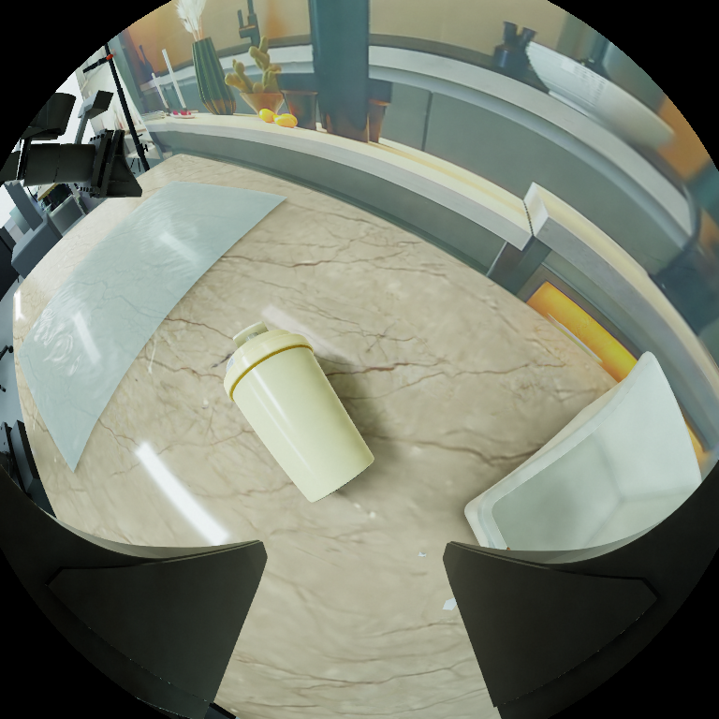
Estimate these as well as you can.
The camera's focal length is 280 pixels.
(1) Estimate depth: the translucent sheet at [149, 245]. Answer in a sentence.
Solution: From the viewpoint of this photo, the translucent sheet at [149, 245] is 15in away.
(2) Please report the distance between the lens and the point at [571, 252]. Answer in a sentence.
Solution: Seen from the camera, the point at [571, 252] lies at a depth of 10in.
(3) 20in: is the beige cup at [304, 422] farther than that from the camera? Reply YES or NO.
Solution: NO.
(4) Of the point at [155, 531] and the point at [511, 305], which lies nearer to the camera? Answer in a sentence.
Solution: Of the point at [511, 305] and the point at [155, 531], the one nearer the lens is the point at [155, 531].
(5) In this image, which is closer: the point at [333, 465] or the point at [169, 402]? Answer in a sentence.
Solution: Between the point at [333, 465] and the point at [169, 402], the one more in the foreground is the point at [333, 465].
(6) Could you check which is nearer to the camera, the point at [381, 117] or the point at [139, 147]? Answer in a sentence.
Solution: Of the point at [381, 117] and the point at [139, 147], the lower depth value goes to the point at [381, 117].
